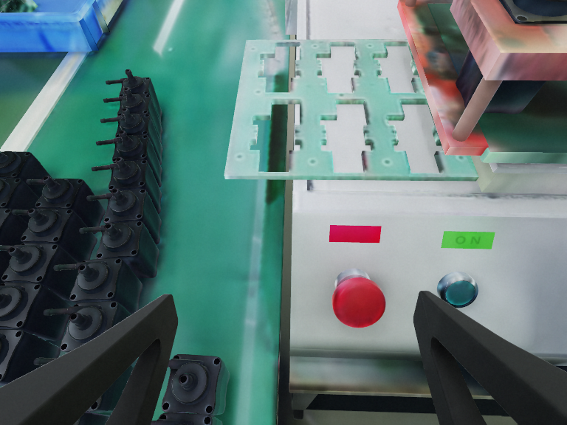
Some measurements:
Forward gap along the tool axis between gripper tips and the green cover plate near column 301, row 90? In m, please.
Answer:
0.253 metres along the approach axis.
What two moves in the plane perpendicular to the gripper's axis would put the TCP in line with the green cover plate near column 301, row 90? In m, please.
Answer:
Go 0.004 metres to the right and 0.037 metres up.
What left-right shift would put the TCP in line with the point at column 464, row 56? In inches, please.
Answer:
Looks like 5.3 inches to the right.
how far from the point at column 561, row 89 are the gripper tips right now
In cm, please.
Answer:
Something like 26.8 centimetres.
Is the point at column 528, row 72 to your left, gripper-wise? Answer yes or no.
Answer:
No
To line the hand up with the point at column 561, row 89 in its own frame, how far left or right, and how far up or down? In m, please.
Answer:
The sideways and vertical offset from the gripper's axis to the point at column 561, row 89 is 0.195 metres to the right and 0.049 metres up.
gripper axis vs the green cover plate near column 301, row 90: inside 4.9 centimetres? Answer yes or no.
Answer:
Yes
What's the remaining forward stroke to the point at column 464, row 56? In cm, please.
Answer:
Roughly 21.6 centimetres ahead of the tips.
